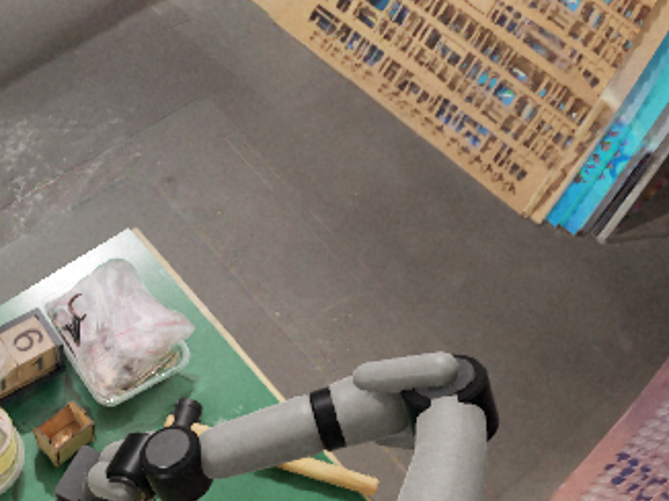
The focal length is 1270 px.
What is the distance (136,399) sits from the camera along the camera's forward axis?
5.561ft

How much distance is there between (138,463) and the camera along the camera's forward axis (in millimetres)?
1311

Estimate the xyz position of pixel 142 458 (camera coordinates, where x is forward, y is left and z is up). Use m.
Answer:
(1.278, 0.192, -0.208)

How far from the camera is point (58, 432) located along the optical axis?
1.647m

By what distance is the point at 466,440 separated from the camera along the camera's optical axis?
116.9 centimetres

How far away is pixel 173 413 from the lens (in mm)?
1665

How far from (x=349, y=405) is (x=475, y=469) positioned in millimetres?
168

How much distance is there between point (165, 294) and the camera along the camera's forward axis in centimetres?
178.4

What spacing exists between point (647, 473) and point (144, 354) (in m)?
1.287

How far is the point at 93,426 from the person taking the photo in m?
1.613

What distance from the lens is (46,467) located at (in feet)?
5.343

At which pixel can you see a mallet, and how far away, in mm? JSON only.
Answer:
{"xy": [345, 479], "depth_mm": 1650}

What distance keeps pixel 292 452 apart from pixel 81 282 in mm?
540

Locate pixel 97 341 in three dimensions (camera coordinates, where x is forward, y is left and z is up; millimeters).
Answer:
(1659, 309, -119)

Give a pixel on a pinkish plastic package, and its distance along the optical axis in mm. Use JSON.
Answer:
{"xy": [138, 348], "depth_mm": 1648}

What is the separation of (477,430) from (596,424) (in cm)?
161.3
